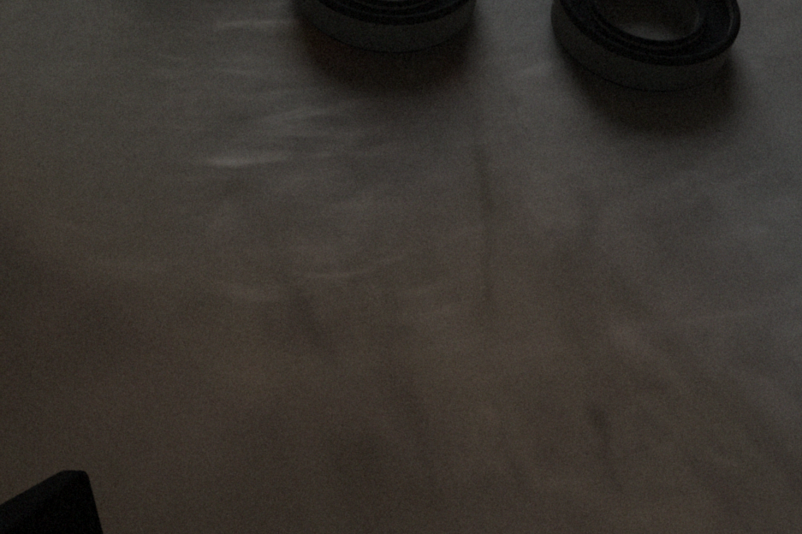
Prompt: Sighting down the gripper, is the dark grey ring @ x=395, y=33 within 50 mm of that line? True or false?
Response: True.

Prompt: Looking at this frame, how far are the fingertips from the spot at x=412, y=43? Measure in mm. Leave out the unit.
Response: 266

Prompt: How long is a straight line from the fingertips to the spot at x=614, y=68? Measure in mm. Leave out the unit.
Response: 271

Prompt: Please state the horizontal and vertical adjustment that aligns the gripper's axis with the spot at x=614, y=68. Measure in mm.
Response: right: 57, down: 20

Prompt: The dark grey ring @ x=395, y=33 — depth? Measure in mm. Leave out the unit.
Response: 349

